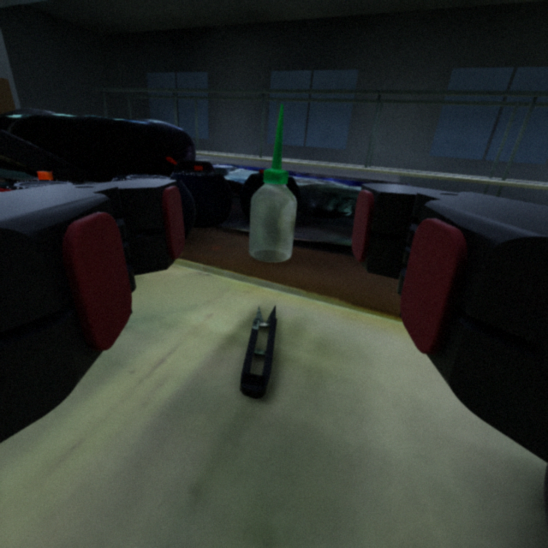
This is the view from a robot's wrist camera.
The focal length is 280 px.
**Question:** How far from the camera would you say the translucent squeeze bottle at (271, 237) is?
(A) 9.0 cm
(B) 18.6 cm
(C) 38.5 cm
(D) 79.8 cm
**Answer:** (C)

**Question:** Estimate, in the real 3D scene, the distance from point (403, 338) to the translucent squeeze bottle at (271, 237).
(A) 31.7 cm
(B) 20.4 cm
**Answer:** (B)

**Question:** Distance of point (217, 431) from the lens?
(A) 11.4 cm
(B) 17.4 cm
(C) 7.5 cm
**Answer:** (B)

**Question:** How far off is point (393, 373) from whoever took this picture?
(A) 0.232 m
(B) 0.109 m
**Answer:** (A)

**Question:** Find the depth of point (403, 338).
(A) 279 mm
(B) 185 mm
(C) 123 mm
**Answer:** (A)

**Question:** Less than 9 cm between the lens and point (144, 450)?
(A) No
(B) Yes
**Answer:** (A)

